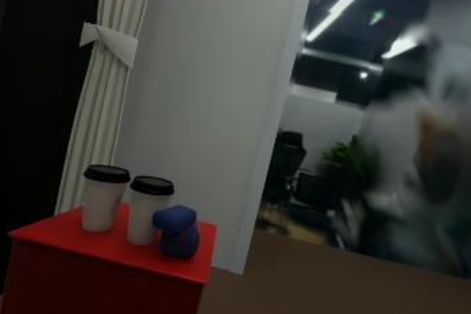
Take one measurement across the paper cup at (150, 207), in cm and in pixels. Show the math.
True size ≈ 12.9 cm
Opposite edges: (148, 244), (152, 176)
Apparent size = sqrt((152 - 148)^2 + (244 - 176)^2) = 68 px
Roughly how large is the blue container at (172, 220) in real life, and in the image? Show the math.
True size ≈ 9.4 cm
Opposite edges: (170, 206), (186, 259)
Apparent size = sqrt((186 - 170)^2 + (259 - 206)^2) = 55 px
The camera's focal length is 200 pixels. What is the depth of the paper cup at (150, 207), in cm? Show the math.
Depth = focal length * true size / apparent size = 200 * 12.9 / 68 = 37.9 cm
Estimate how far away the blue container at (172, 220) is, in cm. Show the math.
Depth = focal length * true size / apparent size = 200 * 9.4 / 55 = 34.2 cm
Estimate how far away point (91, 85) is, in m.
1.015
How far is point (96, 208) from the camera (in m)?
0.374
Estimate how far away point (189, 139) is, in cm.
142.7
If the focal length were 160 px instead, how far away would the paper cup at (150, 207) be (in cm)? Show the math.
Depth = focal length * true size / apparent size = 160 * 12.9 / 68 = 30.4 cm
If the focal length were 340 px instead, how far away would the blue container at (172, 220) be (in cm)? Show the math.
Depth = focal length * true size / apparent size = 340 * 9.4 / 55 = 58.1 cm
